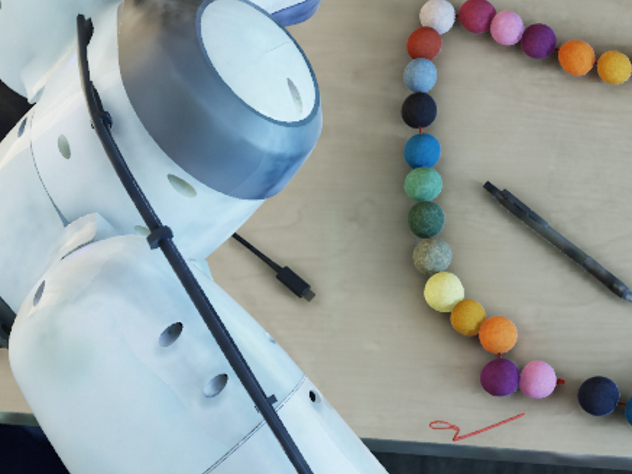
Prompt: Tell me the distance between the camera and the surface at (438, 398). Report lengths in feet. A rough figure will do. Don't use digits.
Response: five feet

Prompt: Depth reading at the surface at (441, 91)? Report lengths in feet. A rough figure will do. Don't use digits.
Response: five feet

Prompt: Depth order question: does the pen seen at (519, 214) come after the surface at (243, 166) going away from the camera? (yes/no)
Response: yes

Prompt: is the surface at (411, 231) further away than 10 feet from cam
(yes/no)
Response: no

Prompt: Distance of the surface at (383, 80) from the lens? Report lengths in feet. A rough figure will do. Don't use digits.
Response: five feet

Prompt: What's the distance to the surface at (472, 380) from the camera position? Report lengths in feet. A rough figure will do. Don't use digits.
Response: five feet

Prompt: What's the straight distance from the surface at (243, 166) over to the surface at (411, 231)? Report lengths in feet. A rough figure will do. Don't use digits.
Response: two feet

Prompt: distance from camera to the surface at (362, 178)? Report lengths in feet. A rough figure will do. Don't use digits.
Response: five feet

